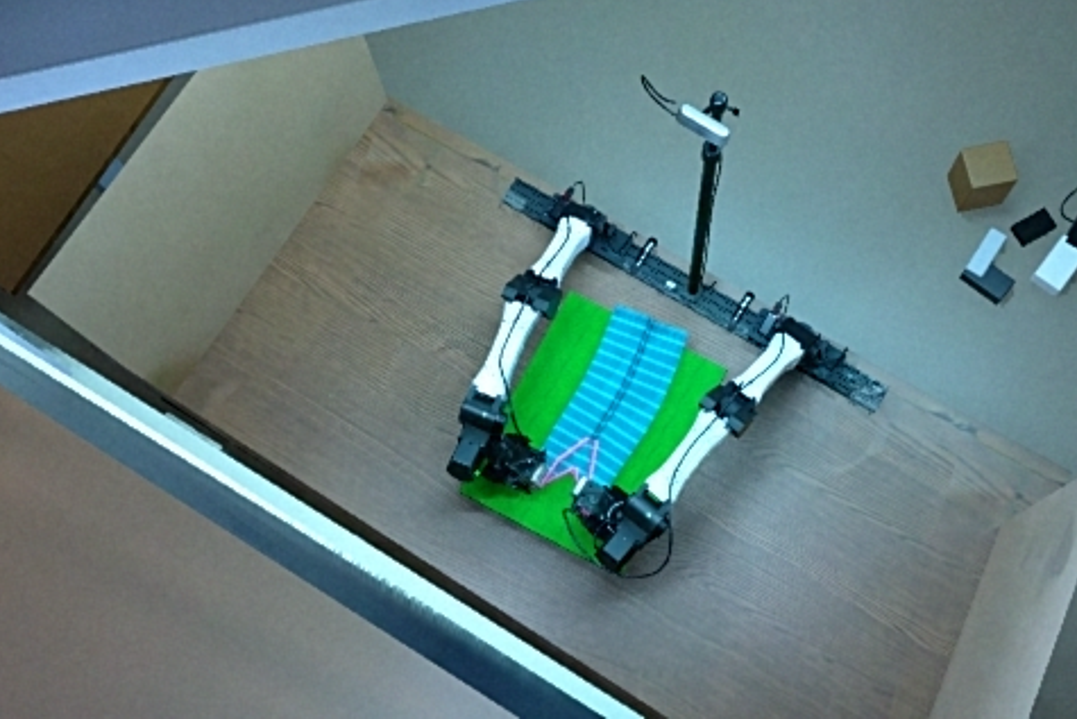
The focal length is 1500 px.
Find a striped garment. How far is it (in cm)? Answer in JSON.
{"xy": [656, 350], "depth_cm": 302.7}
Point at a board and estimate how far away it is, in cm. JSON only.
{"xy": [558, 382], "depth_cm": 302.5}
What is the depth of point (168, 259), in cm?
276.0
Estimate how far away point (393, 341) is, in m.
3.137
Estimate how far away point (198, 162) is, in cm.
265.6
